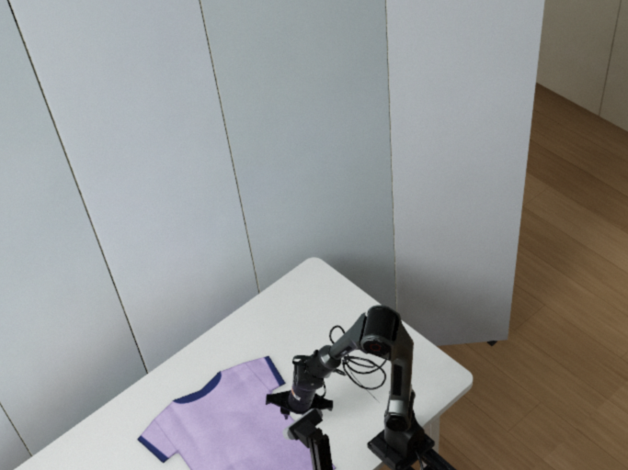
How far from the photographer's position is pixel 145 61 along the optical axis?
6.995 ft

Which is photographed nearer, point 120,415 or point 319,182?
point 120,415

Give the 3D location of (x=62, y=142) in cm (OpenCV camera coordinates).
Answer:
(-57.2, -21.0, 213.4)

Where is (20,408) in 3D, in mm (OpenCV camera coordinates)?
(-768, 455, 2427)

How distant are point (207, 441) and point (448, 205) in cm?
107.2

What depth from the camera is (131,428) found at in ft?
7.88

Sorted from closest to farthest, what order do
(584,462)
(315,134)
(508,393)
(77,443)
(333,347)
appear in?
(333,347) < (77,443) < (315,134) < (584,462) < (508,393)

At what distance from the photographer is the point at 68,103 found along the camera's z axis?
2081 millimetres

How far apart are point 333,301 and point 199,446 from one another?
57.6 cm

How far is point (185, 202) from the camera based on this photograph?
2452 millimetres

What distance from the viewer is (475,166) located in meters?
2.78

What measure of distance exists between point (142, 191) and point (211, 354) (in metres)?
0.51

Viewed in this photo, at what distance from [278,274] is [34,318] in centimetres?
79.2

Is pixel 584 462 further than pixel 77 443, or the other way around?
pixel 584 462

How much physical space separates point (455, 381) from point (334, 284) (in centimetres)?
47.9

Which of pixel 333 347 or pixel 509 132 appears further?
pixel 509 132

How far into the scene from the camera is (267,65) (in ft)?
7.62

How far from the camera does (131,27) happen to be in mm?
2062

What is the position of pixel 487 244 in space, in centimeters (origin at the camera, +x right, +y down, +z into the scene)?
(56.9, 3.2, 302.8)

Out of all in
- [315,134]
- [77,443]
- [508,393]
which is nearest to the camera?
[77,443]

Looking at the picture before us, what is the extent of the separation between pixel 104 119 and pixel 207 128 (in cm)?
28.8

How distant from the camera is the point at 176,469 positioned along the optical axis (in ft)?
7.57

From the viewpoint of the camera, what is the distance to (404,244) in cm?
300.8
